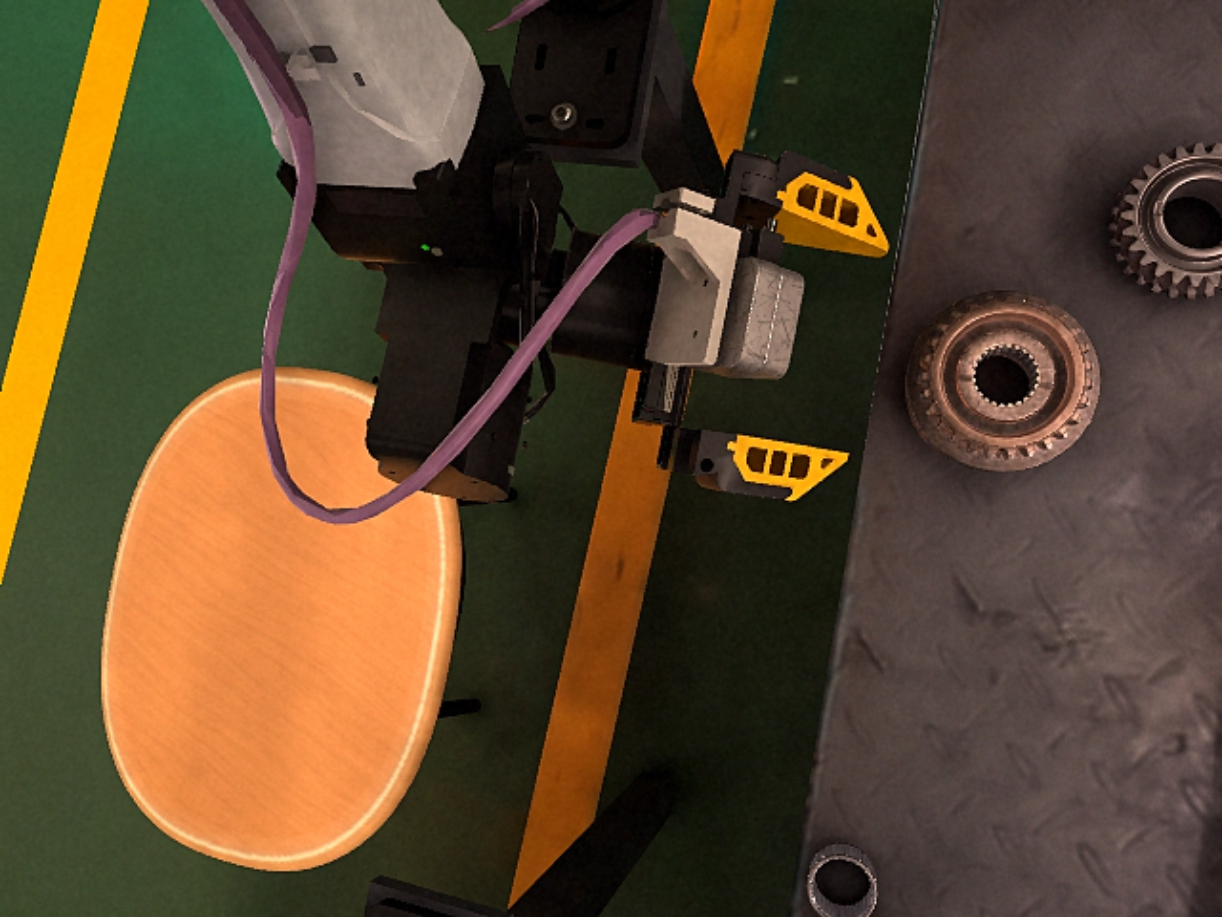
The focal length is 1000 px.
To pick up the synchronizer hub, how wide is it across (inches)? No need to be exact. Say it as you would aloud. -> three inches
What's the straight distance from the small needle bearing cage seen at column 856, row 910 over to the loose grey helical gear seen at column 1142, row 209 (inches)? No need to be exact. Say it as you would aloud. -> fourteen inches
